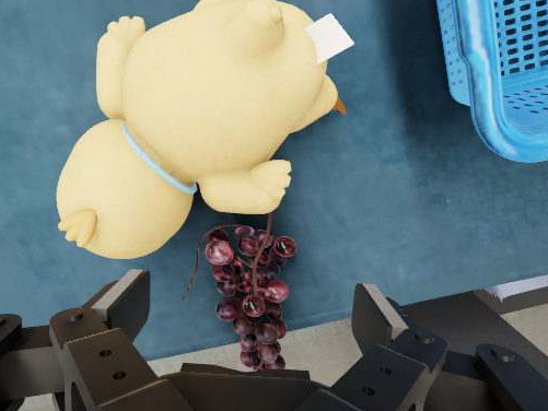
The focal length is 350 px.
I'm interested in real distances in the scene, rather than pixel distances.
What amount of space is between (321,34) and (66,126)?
235 mm

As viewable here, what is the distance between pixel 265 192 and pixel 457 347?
34.9cm

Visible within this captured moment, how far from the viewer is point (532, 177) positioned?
12.19 inches

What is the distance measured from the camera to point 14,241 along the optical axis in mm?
324

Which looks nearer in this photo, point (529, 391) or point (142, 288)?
point (529, 391)

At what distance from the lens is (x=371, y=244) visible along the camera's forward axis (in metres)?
0.324

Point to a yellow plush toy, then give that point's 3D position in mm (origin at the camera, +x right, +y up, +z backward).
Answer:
(161, 106), at (-66, 58, -201)

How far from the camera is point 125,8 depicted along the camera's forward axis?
0.278 metres

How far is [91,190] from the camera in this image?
20.9cm

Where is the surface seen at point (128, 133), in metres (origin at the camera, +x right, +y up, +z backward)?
(-0.095, 0.047, -0.222)

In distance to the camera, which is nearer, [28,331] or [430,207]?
[28,331]

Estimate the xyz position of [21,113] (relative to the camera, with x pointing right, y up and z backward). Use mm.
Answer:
(-223, 82, -297)

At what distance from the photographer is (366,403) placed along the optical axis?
68mm

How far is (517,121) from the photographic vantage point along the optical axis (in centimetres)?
21.6

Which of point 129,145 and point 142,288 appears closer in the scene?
point 142,288

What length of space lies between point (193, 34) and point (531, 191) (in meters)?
0.305

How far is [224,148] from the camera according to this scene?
8.37 inches

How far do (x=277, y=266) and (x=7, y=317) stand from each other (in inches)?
9.00
